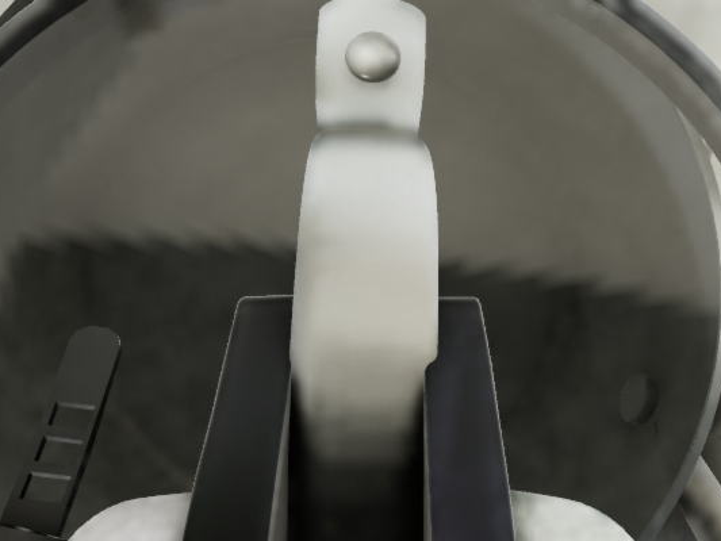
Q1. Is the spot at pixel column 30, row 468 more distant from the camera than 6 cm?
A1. Yes

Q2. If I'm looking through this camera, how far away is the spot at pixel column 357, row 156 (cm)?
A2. 8.7

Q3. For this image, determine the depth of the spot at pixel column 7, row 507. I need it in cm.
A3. 8.7

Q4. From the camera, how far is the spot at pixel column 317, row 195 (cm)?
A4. 8.3

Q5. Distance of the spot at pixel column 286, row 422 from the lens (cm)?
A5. 7.3

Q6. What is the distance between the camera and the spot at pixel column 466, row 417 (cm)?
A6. 7.2

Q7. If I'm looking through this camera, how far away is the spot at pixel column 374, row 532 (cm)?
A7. 7.5

